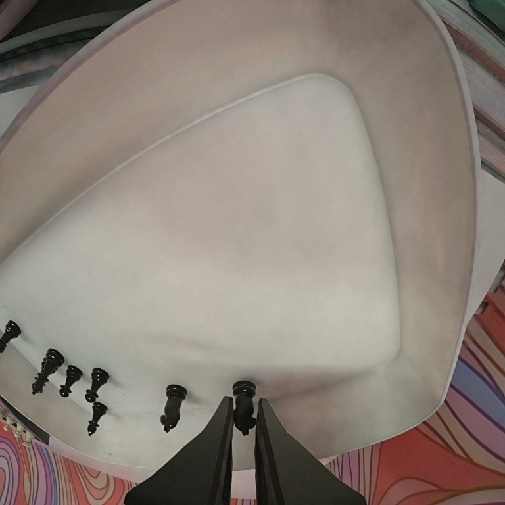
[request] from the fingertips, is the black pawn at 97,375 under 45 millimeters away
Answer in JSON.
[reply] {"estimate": false}
